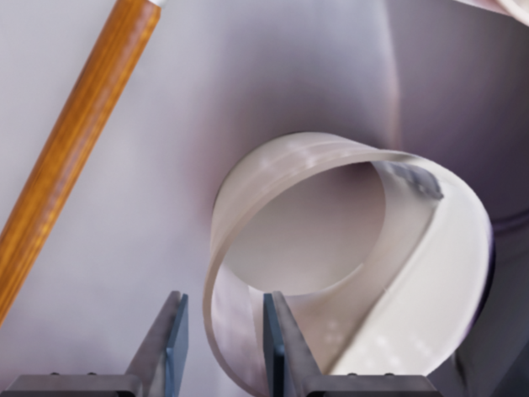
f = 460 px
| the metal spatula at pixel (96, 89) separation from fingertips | 11.4 centimetres |
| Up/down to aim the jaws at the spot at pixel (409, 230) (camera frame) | Up |
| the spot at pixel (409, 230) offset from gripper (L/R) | Right by 9.9 centimetres |
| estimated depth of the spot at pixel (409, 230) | 24.9 centimetres |
